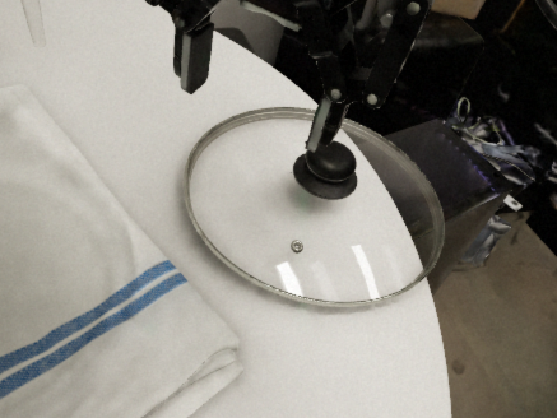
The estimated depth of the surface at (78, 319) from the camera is 34.7cm.
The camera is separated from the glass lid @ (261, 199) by 41.6cm.
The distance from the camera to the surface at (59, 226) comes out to 39.5cm.
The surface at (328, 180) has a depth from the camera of 42.4cm.
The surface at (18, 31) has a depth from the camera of 55.3cm.
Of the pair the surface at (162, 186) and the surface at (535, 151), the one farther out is the surface at (535, 151).
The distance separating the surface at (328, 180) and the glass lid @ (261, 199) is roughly 5.9cm.
